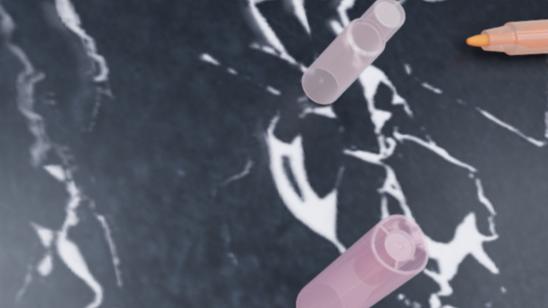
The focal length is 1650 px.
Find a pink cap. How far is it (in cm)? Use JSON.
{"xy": [362, 272], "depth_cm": 32.3}
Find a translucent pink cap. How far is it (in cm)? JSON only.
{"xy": [365, 42], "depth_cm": 34.8}
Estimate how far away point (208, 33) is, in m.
0.366
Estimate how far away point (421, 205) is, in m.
0.373
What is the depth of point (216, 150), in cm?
35.6
